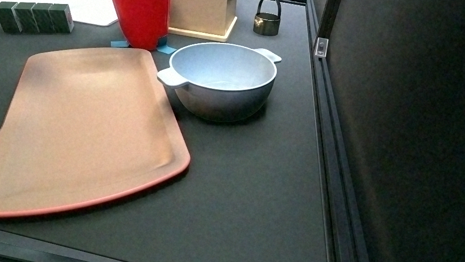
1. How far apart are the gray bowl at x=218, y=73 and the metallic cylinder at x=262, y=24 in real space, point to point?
Around 22.8 cm
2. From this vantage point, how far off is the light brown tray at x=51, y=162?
Around 22.1 cm
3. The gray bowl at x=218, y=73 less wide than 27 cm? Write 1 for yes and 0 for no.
1
